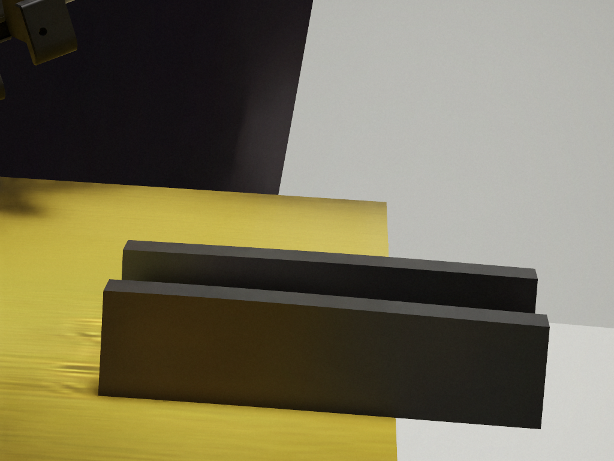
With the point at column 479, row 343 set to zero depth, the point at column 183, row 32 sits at 0.91 m.
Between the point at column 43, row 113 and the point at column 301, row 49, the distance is 0.17 m.
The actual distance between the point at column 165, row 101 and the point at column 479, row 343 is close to 0.94 m.
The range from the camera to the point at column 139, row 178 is 1.43 m.
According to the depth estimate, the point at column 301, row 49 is 1.44 m from the camera.
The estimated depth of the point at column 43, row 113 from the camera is 1.37 m.
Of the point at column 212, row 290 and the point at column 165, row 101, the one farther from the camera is the point at column 165, row 101.
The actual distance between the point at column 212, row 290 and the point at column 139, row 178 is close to 0.92 m.
